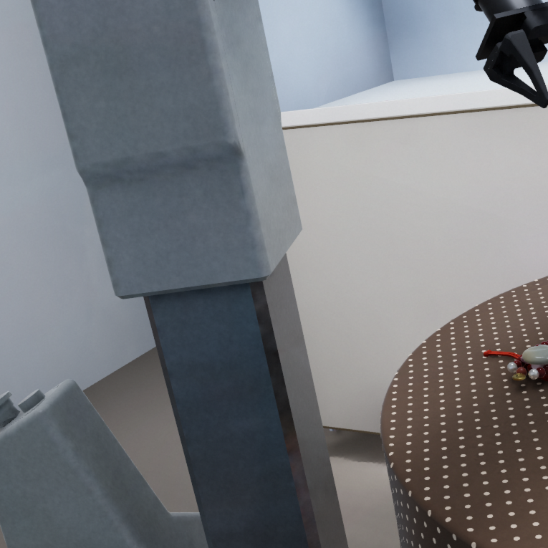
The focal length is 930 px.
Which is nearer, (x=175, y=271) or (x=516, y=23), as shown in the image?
(x=175, y=271)

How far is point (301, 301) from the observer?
2.04 metres

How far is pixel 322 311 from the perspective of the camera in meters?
2.02

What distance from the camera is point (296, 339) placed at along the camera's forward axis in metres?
0.97

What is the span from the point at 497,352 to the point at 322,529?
32.6 centimetres

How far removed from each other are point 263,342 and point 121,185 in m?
0.20

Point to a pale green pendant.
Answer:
(534, 358)

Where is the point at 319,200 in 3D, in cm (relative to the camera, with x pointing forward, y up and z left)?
(193.2, 15.2, -9.4)

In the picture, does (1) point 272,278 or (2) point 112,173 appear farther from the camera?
(1) point 272,278

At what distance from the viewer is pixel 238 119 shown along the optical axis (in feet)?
2.66

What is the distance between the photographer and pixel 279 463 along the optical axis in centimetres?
92.8

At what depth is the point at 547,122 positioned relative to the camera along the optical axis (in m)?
1.59

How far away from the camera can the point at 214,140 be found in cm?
80.3

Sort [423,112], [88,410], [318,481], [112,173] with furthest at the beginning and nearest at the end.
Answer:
[423,112] → [88,410] → [318,481] → [112,173]

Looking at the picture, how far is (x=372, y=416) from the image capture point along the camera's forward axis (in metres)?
2.02

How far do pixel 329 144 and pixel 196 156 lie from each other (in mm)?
1086

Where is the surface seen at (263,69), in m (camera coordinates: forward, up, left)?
(0.918, 0.203, 0.010)

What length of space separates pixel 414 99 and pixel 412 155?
0.352 ft
